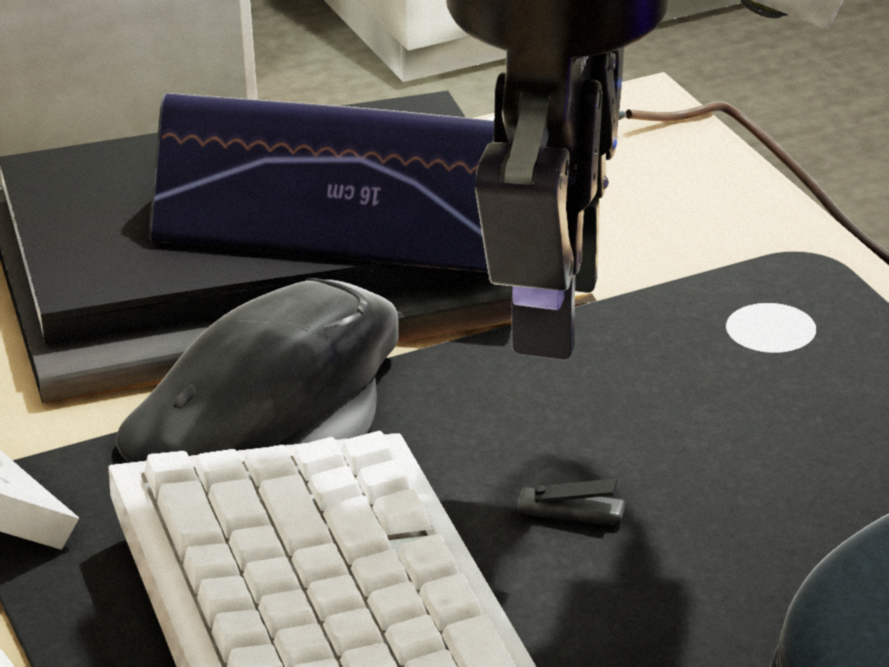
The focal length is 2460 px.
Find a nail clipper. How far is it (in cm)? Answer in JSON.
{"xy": [585, 498], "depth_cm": 93.8}
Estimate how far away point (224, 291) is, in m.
1.033
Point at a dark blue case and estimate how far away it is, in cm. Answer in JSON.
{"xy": [413, 175], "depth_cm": 103.5}
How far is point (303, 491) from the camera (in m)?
0.902
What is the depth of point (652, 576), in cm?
90.9
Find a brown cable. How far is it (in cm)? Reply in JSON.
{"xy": [800, 171], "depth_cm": 119.3}
